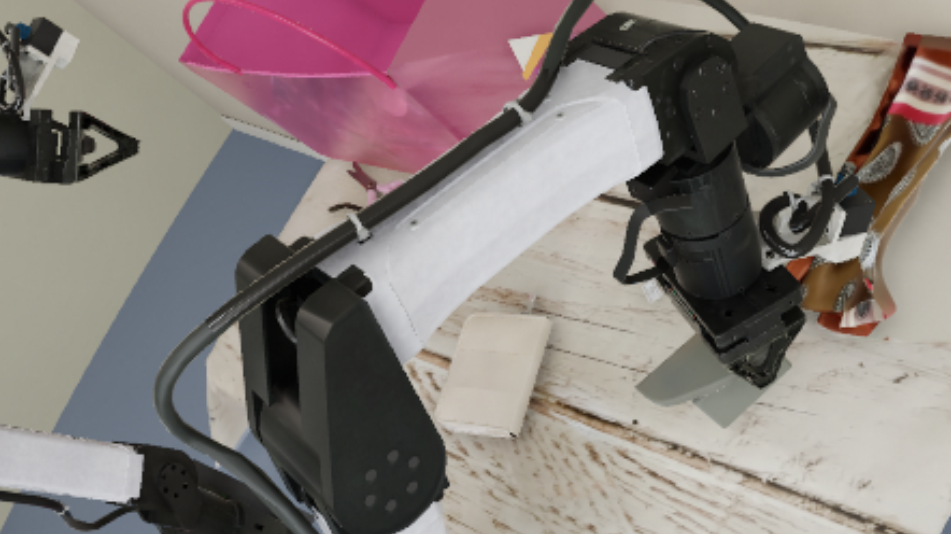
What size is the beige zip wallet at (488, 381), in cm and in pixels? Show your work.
Actual size ≈ 11.5 cm
Endpoints: (473, 434), (509, 314)
Size in pixels = √((509 − 473)² + (434 − 314)²) = 125 px
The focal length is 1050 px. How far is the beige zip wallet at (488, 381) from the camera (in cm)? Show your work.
Depth = focal length × actual size / size in pixels = 1050 × 11.5 / 125 = 96.6 cm
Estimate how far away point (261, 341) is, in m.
0.467
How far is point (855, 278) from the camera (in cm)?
77.8
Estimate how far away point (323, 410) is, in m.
0.433
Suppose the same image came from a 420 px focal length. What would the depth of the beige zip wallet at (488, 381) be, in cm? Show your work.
Depth = focal length × actual size / size in pixels = 420 × 11.5 / 125 = 38.6 cm
